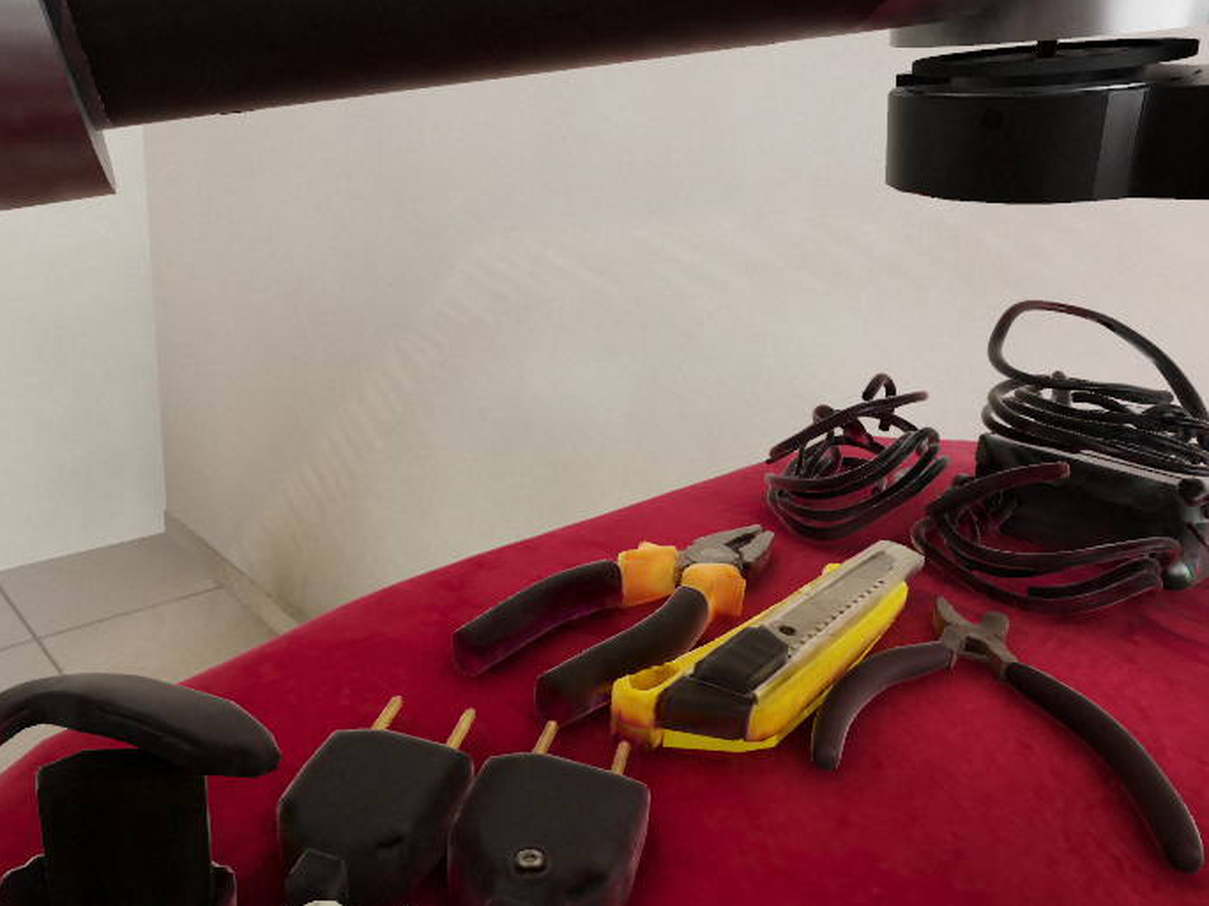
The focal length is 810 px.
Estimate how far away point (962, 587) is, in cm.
31.2
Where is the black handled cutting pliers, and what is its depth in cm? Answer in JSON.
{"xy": [980, 645], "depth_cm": 25.6}
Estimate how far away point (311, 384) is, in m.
1.50
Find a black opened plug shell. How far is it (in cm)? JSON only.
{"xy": [115, 846], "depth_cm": 13.4}
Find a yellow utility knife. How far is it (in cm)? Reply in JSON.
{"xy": [787, 687], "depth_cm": 20.7}
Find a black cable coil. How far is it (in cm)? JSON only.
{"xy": [826, 479], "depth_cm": 32.9}
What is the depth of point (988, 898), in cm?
16.7
